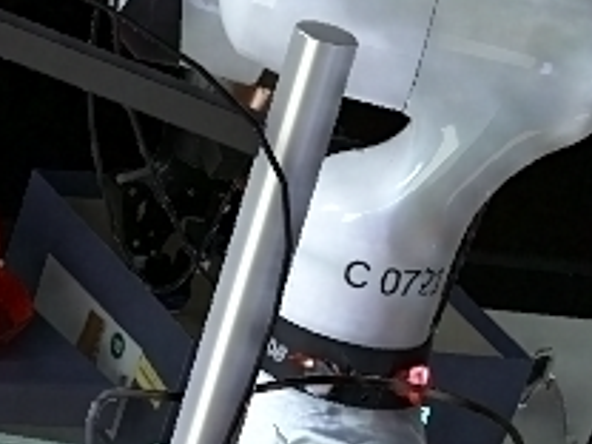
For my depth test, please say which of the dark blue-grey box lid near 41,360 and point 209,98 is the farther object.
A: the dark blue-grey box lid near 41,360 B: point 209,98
A: the dark blue-grey box lid near 41,360
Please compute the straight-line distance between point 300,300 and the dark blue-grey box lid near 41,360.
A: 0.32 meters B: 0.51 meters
B: 0.51 meters
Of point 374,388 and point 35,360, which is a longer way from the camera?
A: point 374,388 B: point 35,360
B: point 35,360
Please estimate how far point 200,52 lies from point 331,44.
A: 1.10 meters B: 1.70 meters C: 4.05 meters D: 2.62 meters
A: 1.10 meters
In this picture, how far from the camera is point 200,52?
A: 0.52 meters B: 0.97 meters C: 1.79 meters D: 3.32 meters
D: 3.32 meters
